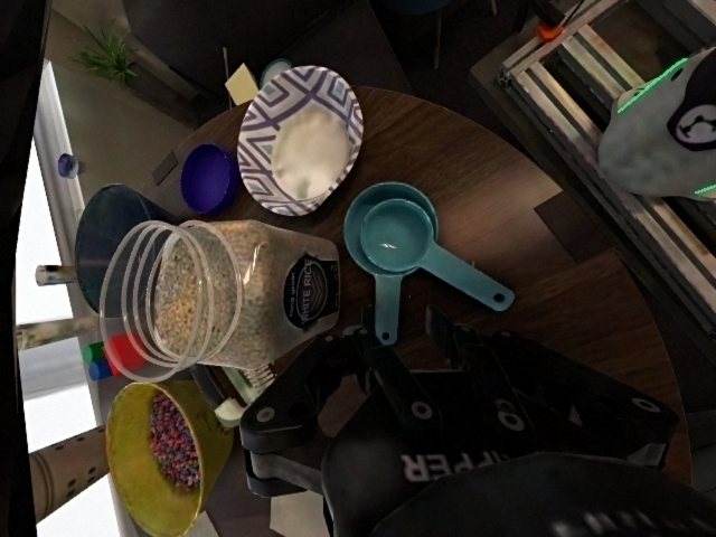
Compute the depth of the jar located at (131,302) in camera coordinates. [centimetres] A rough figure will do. 15 centimetres
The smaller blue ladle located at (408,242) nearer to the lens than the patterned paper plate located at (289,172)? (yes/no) yes
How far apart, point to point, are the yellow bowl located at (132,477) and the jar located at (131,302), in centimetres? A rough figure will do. 32 centimetres
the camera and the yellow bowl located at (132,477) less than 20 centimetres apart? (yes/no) no
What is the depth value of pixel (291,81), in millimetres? 235 millimetres
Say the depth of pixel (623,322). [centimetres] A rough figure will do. 17 centimetres
